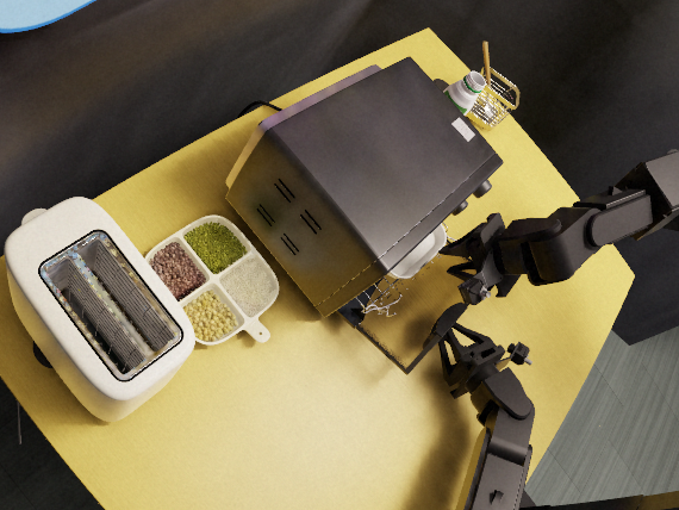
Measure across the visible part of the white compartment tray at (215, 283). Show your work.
Actual size ≈ 19.3 cm
Edges: (184, 226), (256, 341)
Size in the image = sqrt((256 - 184)^2 + (341 - 226)^2) = 136 px
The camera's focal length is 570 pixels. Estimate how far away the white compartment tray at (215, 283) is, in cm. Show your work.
Distance = focal length * actual size / size in the image = 570 * 19.3 / 136 = 80.9 cm
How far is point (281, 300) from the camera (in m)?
0.824
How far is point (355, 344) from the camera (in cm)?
84.1
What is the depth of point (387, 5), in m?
1.639
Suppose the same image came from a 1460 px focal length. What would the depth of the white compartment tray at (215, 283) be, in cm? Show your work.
Distance = focal length * actual size / size in the image = 1460 * 19.3 / 136 = 207.2 cm
